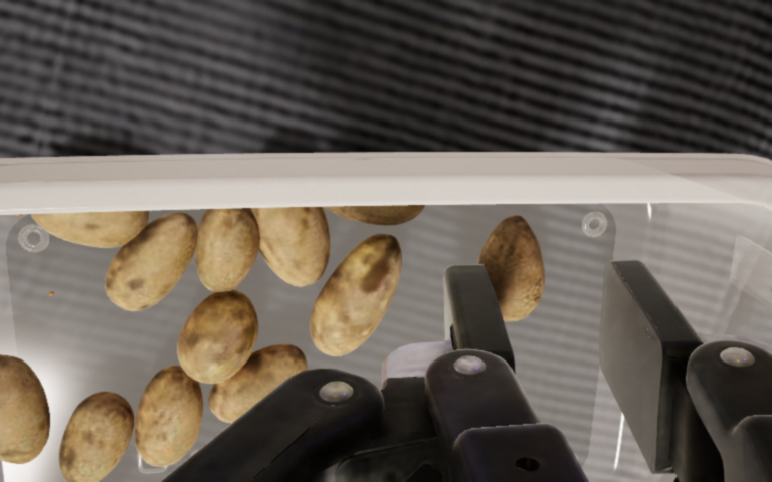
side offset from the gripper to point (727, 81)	Right: 3.8 cm.
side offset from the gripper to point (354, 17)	Left: 3.4 cm.
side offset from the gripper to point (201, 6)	Left: 6.0 cm.
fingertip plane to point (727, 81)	2.3 cm.
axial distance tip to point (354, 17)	1.2 cm.
